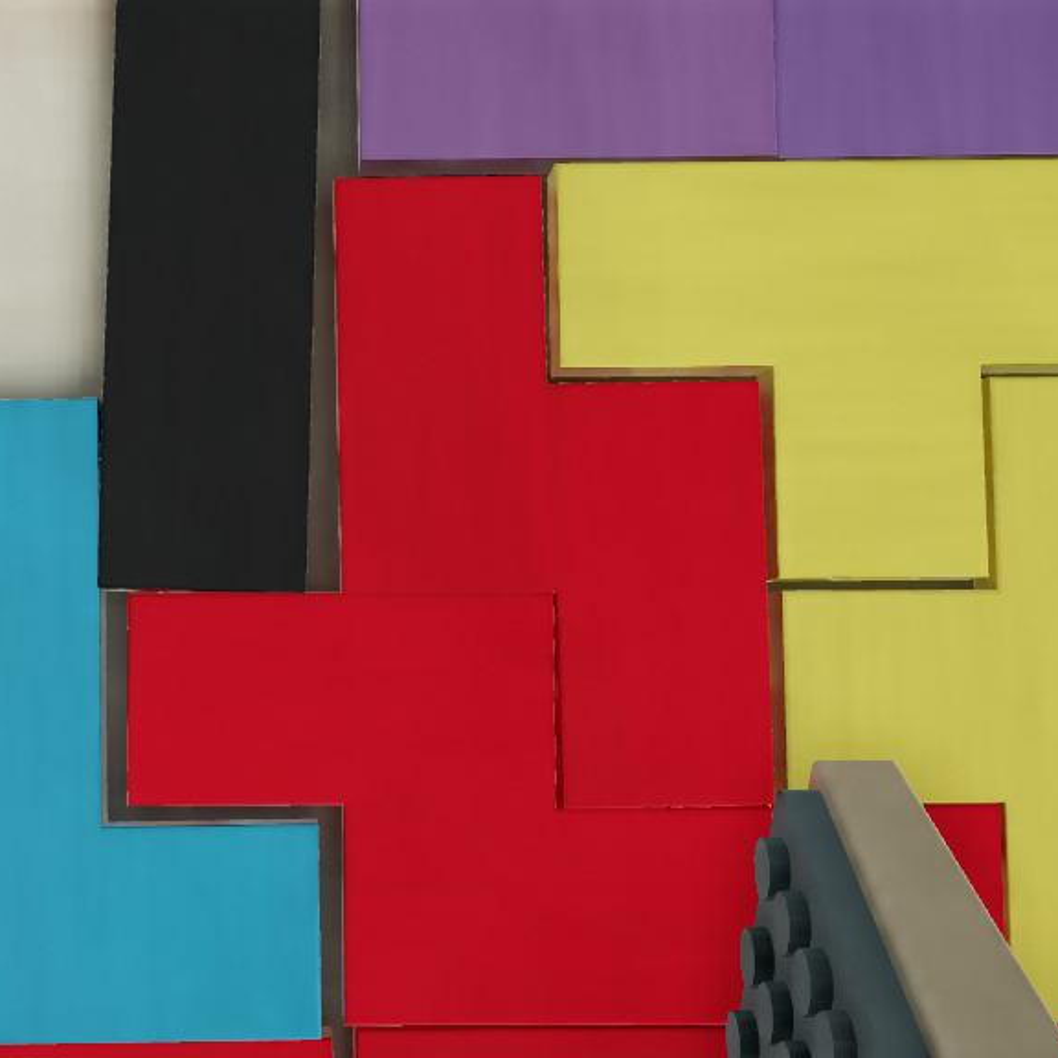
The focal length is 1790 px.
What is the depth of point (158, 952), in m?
0.123
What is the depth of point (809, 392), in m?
0.126
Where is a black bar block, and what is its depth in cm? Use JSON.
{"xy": [197, 166], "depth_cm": 12.8}
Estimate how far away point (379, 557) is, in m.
0.125
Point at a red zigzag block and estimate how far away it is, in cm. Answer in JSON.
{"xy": [678, 888], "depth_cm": 12.4}
